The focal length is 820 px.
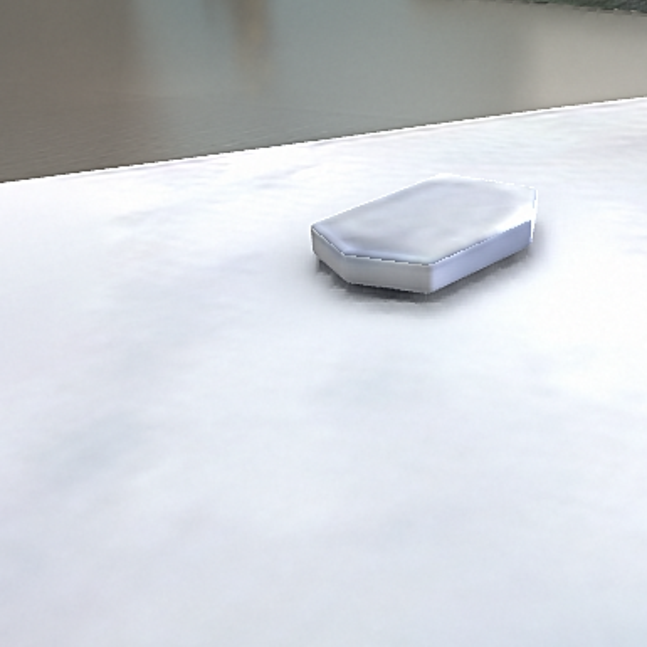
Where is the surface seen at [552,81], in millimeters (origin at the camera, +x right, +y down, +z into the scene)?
(69, -73, 236)

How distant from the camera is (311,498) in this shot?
90 mm

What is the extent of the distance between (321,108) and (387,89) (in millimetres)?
25

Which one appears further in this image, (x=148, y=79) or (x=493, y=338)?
(x=148, y=79)

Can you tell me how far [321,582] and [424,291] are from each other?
5.3 centimetres

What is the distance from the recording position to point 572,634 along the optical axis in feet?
0.239

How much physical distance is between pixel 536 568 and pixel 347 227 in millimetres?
67

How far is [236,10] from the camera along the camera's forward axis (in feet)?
1.145

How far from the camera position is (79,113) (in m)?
0.232

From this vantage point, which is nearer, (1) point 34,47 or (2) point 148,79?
(2) point 148,79

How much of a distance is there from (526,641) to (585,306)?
0.059m

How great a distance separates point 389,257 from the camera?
0.400ft

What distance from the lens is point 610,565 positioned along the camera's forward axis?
0.079 metres

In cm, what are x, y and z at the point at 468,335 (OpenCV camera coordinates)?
(2.0, 0.2, 11.4)

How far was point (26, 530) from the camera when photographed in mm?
89

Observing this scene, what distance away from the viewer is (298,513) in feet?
0.289

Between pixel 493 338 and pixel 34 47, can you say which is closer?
pixel 493 338
